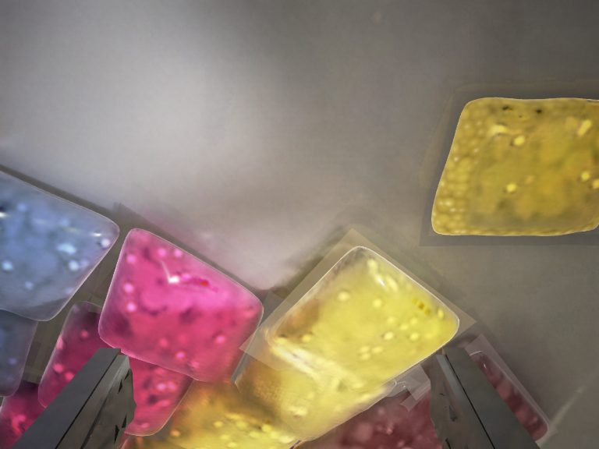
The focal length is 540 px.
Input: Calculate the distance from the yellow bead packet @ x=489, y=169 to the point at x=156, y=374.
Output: About 12.2 cm.
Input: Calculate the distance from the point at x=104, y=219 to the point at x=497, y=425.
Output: About 11.8 cm.
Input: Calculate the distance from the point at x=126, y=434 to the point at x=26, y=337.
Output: About 5.8 cm.
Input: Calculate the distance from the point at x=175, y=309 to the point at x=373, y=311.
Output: About 5.9 cm.
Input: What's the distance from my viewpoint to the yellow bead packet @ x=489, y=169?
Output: I'd say 13.8 cm.
